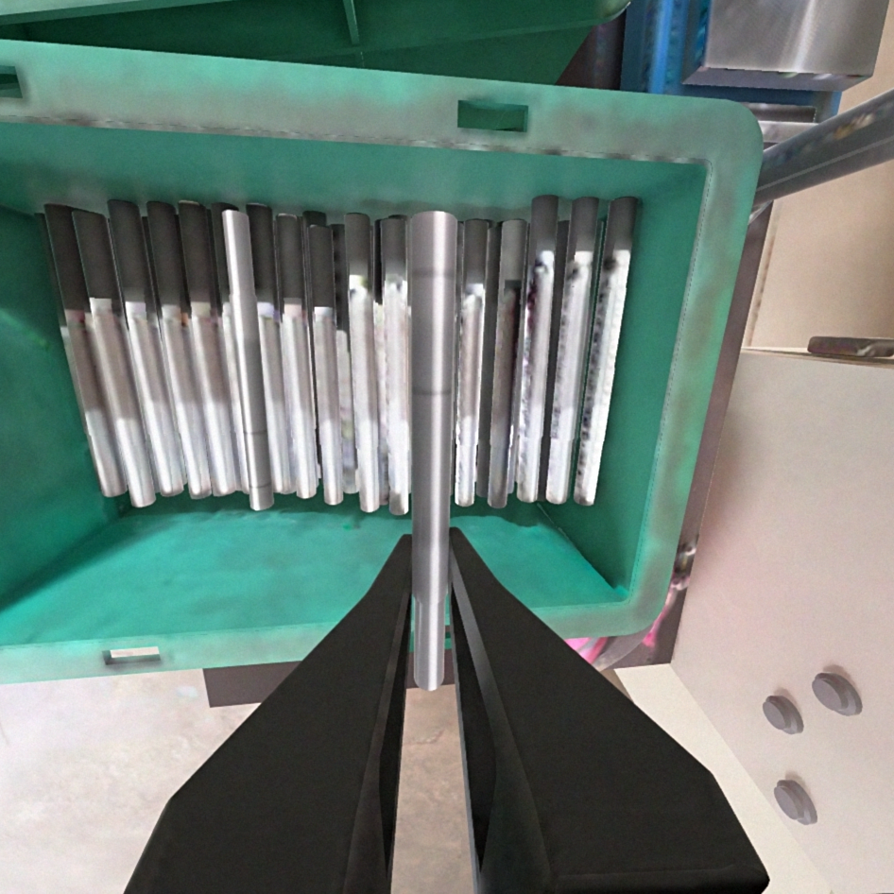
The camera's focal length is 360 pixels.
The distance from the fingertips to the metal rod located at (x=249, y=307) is 12.9 cm.
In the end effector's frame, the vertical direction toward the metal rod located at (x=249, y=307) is up.
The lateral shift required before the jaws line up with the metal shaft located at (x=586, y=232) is 6.6 cm right.
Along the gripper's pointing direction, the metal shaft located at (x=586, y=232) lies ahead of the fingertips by 7.8 cm.
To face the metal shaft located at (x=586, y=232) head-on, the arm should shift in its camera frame up.
